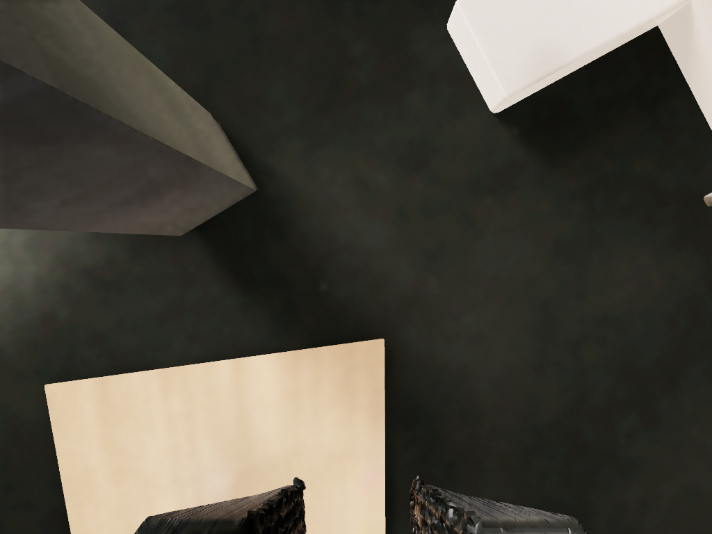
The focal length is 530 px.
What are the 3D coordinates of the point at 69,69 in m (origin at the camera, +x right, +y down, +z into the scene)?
(-0.052, -0.036, 0.097)

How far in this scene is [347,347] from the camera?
10.31 inches

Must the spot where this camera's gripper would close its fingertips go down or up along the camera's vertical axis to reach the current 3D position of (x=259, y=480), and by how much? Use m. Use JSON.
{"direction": "down", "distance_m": 0.032}

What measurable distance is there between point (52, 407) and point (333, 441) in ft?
0.46

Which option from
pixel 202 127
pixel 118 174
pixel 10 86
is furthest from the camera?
pixel 202 127

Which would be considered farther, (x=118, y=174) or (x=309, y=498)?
(x=309, y=498)

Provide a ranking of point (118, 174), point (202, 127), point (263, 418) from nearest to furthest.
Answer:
point (118, 174), point (202, 127), point (263, 418)

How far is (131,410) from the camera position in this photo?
0.27 m

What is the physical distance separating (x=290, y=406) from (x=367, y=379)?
0.04 meters

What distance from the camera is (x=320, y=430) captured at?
0.26 meters

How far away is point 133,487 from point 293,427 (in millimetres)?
86

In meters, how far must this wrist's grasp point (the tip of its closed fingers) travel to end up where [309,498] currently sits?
0.11

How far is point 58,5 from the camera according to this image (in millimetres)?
114

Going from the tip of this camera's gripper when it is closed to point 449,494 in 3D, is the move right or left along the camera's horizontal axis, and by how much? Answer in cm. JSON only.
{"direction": "right", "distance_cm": 2.3}

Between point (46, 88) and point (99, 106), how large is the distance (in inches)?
0.67

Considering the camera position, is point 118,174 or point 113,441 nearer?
point 118,174

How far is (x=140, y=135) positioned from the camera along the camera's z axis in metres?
0.12

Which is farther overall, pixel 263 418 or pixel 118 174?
pixel 263 418

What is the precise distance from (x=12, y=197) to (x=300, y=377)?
0.17 meters

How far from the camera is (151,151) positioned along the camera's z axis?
134mm

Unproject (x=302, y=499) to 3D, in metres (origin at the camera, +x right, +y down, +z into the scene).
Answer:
(-0.016, 0.069, 0.158)

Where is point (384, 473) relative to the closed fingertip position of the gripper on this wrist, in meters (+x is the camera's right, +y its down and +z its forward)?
(0.013, 0.028, 0.098)

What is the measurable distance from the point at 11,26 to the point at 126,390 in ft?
0.71

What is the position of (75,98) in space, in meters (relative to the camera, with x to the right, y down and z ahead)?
(-0.048, -0.029, 0.092)

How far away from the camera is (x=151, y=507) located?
0.875 ft

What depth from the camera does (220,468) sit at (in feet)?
0.87

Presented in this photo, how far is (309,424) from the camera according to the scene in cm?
26.4
